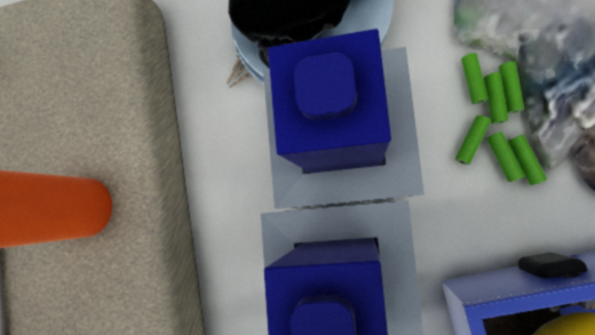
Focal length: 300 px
What's the camera's distance to the blue block located at (319, 109)?
Answer:
around 11.6 cm
What's the camera's distance to the orange cylinder located at (20, 202)?
Answer:
around 19.1 cm
What's the camera's distance to the green cylinder located at (502, 146)?
Answer:
around 22.5 cm
